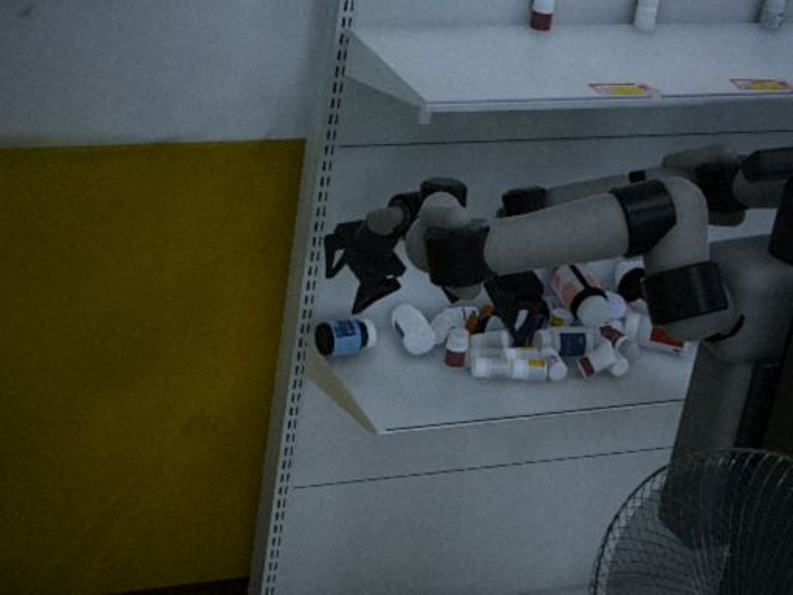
The distance separating the pink label bottle at <593, 307> and the white bottle at <415, 338> is roughly 0.9 feet.
The z-distance from the camera to the pink label bottle at <593, 307> is 10.1 feet.
The white bottle at <415, 338> lies at roughly 10.0 feet from the camera.
